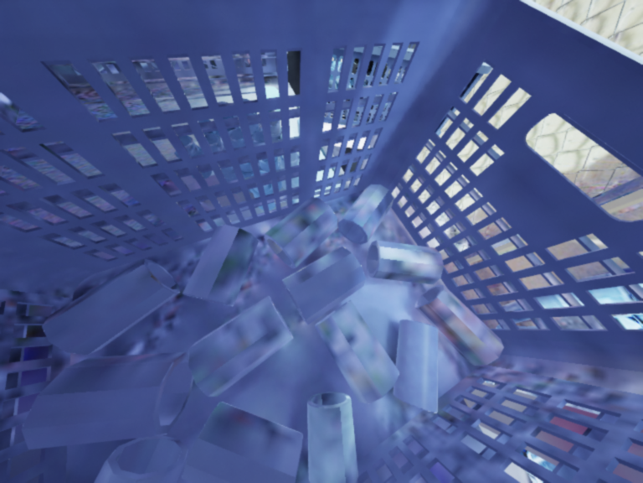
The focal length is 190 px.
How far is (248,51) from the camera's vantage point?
0.115 m

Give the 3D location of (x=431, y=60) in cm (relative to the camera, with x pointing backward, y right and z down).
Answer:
(-16.9, 10.0, -16.5)

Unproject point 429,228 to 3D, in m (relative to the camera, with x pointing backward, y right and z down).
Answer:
(-0.263, 0.154, -0.018)

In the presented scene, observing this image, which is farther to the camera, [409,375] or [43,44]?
[409,375]

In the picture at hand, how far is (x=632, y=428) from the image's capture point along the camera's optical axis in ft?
0.361

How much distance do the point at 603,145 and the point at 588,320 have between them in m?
0.137

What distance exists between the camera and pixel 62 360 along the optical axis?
17.9cm

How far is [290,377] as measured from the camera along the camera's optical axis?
0.200 metres

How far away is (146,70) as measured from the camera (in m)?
0.386

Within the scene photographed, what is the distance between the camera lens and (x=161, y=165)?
14.8cm

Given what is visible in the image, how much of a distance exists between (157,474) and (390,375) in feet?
0.617

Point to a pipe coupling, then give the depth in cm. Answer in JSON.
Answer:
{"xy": [459, 317], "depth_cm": 20.5}

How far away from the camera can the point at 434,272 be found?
225 mm

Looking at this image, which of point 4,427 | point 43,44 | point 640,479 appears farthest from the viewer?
point 4,427

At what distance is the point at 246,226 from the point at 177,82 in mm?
175

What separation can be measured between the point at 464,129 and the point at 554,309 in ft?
0.606

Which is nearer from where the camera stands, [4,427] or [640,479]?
[640,479]

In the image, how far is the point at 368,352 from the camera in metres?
0.175
